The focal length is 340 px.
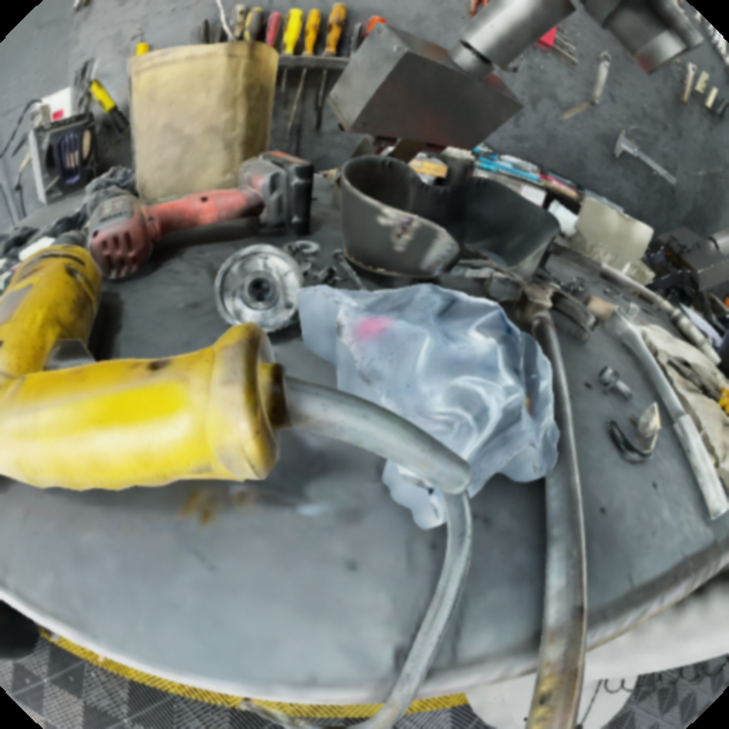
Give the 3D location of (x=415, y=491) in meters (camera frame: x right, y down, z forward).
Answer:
(0.019, 0.048, 0.118)

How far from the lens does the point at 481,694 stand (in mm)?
495

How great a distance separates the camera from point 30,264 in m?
0.126

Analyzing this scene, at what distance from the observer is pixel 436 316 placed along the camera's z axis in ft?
0.477

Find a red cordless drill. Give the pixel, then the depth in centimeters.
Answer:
(131, 232), 20.3 centimeters

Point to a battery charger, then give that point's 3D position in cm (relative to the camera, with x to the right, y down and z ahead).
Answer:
[57, 171], at (-55.6, -35.0, 34.9)

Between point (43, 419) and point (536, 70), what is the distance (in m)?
0.769

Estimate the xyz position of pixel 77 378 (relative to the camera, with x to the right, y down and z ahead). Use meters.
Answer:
(-0.092, 0.004, 0.080)

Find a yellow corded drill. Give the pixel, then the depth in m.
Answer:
(239,419), 0.071 m

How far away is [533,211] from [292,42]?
0.481 meters

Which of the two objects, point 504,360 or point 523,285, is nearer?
point 504,360

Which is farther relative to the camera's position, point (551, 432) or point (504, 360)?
point (551, 432)

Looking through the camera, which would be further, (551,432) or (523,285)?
(523,285)

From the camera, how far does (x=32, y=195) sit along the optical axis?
47.4cm

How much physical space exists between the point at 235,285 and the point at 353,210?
0.318ft

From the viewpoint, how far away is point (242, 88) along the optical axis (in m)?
0.273

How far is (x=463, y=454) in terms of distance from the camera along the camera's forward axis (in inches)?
4.93

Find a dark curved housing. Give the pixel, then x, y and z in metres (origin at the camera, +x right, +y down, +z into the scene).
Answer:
(375, 205), at (0.007, -0.102, 0.200)

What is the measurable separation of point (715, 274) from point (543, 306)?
0.483 metres

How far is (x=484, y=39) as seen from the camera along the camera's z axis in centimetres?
14.6

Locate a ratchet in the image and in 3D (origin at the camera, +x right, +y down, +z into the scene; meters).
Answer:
[695, 447], at (0.266, 0.067, 0.169)

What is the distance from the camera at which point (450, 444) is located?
0.120m
